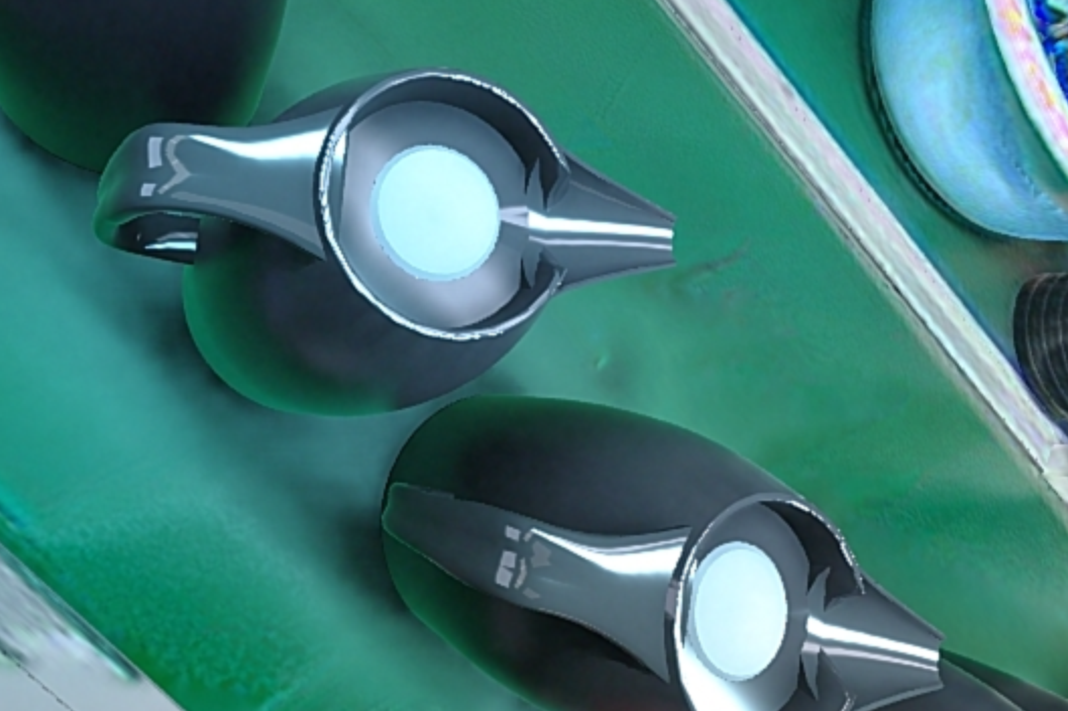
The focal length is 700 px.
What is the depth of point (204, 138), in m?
0.18
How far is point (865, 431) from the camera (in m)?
0.51
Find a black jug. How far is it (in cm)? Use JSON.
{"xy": [649, 653], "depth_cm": 19.4}
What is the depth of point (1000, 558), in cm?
53.8
